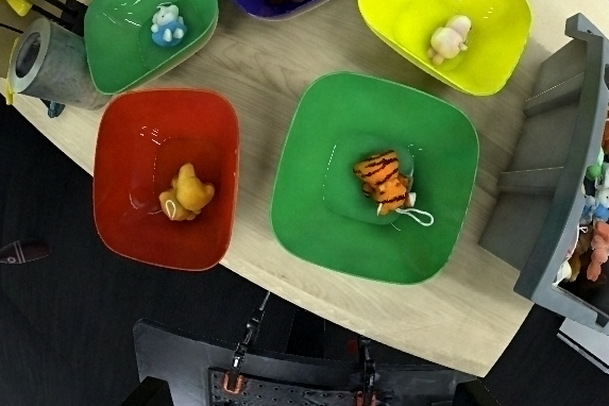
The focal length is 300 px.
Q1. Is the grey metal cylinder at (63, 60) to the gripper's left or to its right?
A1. left

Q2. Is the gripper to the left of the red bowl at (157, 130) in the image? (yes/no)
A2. no

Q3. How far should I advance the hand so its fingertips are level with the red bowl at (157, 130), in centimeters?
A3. 27.0 cm

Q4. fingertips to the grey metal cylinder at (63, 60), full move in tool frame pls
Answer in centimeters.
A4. 31.5 cm to the left, 23.1 cm up, 16.1 cm forward

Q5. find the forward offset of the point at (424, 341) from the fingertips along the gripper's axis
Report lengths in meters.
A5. 0.296 m

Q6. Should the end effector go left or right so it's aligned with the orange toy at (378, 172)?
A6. right

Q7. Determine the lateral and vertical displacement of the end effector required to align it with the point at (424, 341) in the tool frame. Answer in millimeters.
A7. 155 mm to the right, 147 mm down

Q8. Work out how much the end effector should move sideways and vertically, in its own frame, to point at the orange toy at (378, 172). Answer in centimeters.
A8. 6.8 cm to the right, 9.1 cm up

